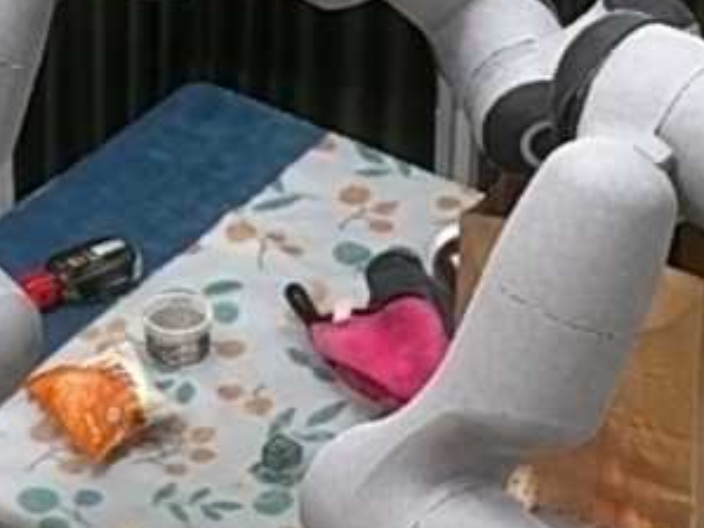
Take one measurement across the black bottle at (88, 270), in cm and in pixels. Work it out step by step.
Actual size ≈ 7.7 cm
Opposite edges: (55, 282), (138, 253)
Size in the image = √((138 − 55)² + (282 − 253)²) = 88 px
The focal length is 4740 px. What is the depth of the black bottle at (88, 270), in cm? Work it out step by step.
Depth = focal length × actual size ÷ size in the image = 4740 × 7.7 ÷ 88 = 414.8 cm
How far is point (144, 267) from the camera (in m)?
4.010
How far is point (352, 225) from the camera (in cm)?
406.8
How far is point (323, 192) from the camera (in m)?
4.107
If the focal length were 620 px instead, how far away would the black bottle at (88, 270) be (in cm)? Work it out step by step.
Depth = focal length × actual size ÷ size in the image = 620 × 7.7 ÷ 88 = 54.2 cm
